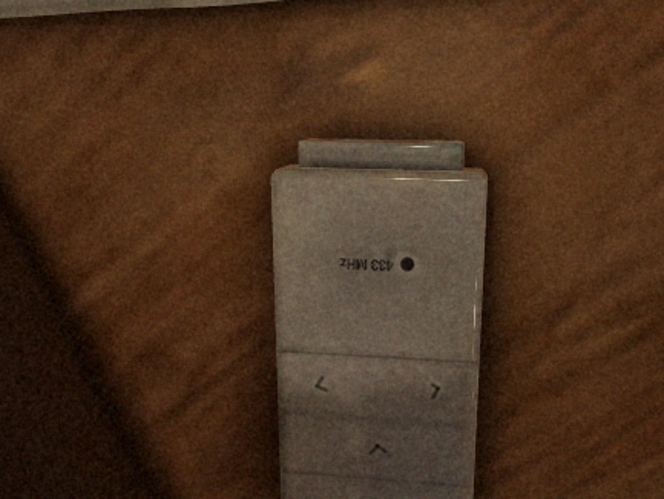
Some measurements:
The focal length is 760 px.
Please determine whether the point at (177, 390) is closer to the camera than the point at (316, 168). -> no
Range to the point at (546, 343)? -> approx. 16.1 cm
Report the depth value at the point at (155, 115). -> approx. 17.0 cm
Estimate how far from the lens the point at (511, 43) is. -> approx. 15.1 cm
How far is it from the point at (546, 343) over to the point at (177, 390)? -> approx. 8.7 cm
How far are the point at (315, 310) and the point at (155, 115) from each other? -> approx. 5.6 cm
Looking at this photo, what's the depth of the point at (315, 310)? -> approx. 15.4 cm
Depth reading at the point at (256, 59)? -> approx. 16.3 cm
